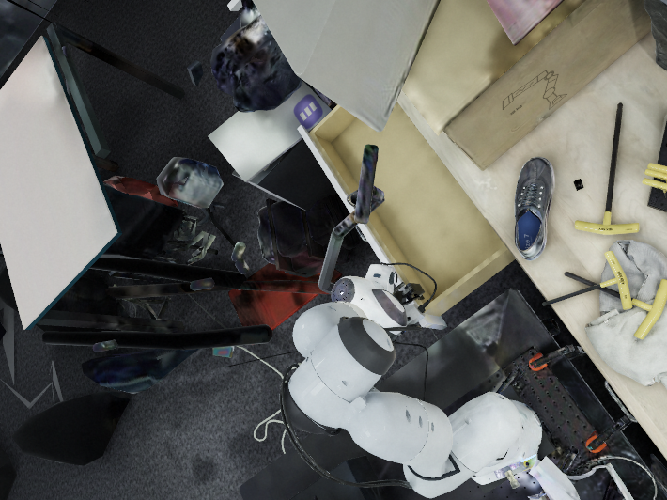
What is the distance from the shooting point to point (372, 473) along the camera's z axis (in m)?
1.608

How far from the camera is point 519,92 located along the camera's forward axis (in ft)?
4.130

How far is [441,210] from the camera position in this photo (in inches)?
67.26

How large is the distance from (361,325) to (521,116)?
701 millimetres

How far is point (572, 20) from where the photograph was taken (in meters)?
1.140

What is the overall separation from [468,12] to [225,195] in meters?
2.159

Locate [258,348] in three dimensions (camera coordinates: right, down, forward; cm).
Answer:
(-36.0, 47.3, 288.3)

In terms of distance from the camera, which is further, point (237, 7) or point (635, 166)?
point (237, 7)

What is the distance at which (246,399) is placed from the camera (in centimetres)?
286.7

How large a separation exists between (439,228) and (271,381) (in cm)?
142.2

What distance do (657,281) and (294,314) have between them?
1.816 meters

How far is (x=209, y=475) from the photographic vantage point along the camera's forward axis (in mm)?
2910

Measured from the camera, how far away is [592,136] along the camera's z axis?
4.456 ft

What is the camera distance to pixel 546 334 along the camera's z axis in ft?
4.762

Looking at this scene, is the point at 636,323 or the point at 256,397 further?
the point at 256,397

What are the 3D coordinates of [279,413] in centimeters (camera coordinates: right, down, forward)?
(-24.9, 75.1, 275.0)

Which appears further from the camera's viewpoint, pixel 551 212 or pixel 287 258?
pixel 287 258

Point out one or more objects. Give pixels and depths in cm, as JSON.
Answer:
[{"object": "grey cloth", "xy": [645, 272], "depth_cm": 122.3}, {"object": "yellow handle hex key", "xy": [610, 257], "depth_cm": 125.7}, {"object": "headset", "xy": [555, 481], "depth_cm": 127.5}, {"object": "grey sneaker", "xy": [535, 221], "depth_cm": 137.7}]
